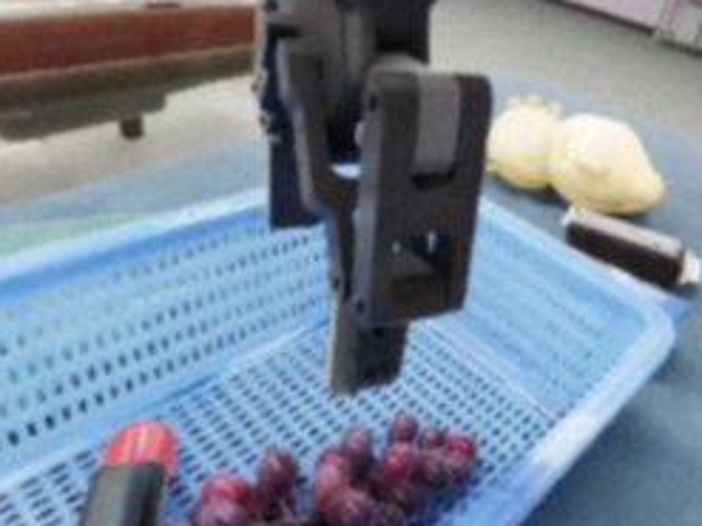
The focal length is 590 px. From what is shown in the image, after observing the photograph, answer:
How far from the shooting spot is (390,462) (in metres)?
0.322

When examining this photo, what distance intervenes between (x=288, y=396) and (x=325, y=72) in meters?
0.283

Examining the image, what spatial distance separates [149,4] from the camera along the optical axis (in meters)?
1.119

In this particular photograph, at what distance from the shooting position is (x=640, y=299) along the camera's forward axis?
0.335m

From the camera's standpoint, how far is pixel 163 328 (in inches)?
15.40

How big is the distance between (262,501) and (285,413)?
7.1 cm

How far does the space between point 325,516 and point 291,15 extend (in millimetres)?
236

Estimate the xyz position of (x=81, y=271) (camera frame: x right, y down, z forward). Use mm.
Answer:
(-125, 2, 355)

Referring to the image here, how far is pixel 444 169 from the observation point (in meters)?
0.125

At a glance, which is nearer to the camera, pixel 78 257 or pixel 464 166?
pixel 464 166

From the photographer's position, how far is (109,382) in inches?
15.05

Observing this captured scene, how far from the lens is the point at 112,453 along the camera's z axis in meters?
0.337

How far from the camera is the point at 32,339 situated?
35.2cm

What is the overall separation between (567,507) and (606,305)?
0.122 metres

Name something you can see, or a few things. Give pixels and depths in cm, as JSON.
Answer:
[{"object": "yellow plush toy", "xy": [541, 154], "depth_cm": 61.1}]

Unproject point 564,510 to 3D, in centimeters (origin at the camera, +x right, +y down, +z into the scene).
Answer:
(13.0, 14.6, 33.9)
